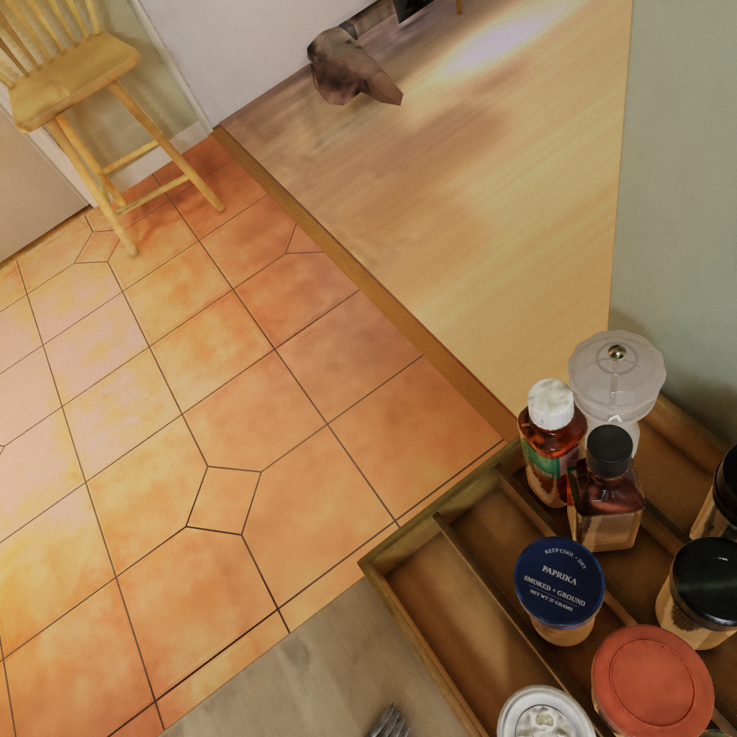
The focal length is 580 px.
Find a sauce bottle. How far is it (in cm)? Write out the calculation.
Location: (597, 521)
Opposite edges: (567, 489), (641, 487)
Apparent size = sqrt((641 - 567)**2 + (489 - 487)**2) = 74 px
Real size ~ 4.7 cm
Distance from the camera = focal length * real size / apparent size = 580 * 4.7 / 74 = 36.8 cm
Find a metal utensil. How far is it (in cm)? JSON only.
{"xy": [382, 734], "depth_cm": 42.0}
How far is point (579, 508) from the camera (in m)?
0.375
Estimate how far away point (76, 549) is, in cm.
171.3
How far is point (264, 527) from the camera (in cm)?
157.5
